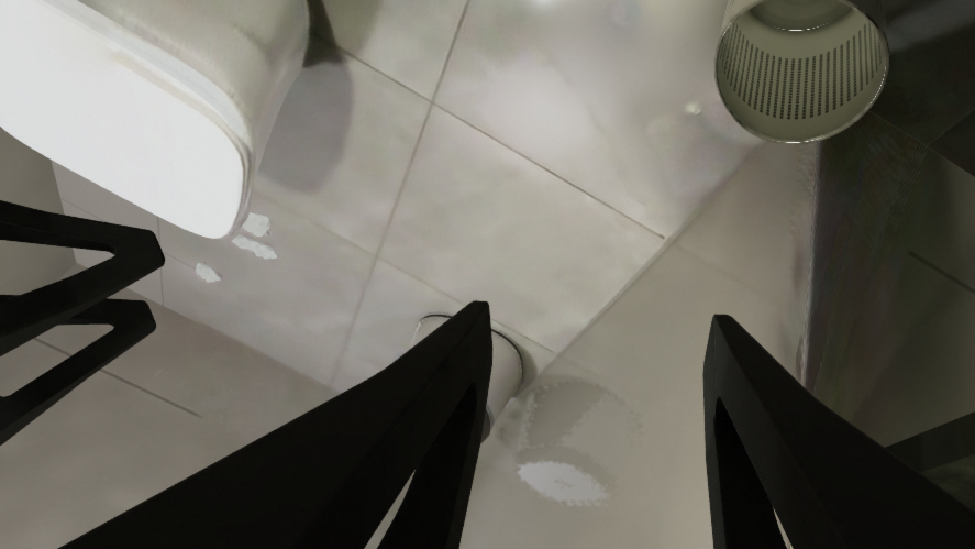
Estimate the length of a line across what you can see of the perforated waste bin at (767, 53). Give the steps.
Physical size: about 20.7 cm
Edge pixels: (714, 57), (890, 57)
Size in the image = 890 - 714 = 176 px
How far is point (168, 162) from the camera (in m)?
1.063
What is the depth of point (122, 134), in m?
1.046
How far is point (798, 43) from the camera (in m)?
1.006
